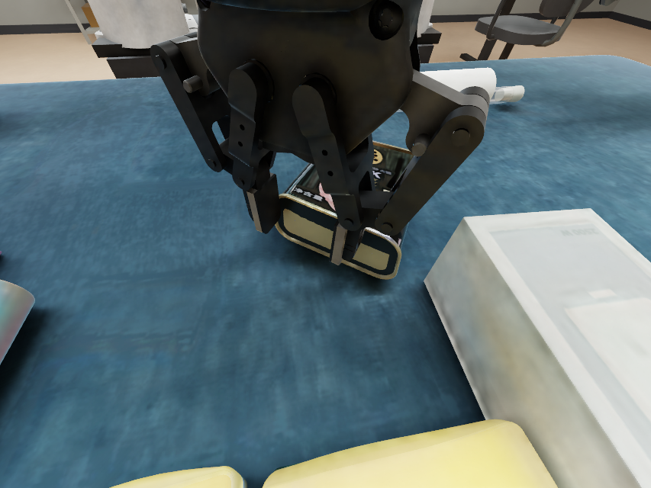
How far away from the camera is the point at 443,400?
14.7 centimetres

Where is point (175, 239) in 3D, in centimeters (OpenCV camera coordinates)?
(-12.4, -0.4, 20.3)

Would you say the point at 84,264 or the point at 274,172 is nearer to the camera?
the point at 84,264

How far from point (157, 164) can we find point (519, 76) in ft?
1.944

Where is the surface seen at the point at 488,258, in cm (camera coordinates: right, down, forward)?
(7.8, 0.7, 12.8)

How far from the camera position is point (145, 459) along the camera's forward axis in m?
0.120

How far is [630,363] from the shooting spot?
100 millimetres

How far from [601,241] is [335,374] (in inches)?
6.17

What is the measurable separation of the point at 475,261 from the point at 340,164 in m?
0.091

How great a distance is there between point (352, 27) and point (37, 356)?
232mm

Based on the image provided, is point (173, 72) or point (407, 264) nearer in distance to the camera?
point (173, 72)

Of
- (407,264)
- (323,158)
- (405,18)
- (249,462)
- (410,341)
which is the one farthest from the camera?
(407,264)

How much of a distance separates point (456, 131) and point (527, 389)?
11.2cm

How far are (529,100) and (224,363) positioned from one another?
0.534 m

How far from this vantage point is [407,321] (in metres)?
0.174

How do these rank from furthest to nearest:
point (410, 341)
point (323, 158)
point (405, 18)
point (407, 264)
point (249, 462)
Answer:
point (407, 264) → point (410, 341) → point (249, 462) → point (323, 158) → point (405, 18)

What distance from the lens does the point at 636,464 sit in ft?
0.266

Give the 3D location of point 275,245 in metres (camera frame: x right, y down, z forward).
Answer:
(-0.042, 0.001, 0.205)

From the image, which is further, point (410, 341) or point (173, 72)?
point (410, 341)

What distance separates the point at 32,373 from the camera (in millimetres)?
138

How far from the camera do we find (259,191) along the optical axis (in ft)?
0.484

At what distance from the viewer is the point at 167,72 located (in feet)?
0.357

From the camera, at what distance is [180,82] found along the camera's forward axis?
0.359 feet
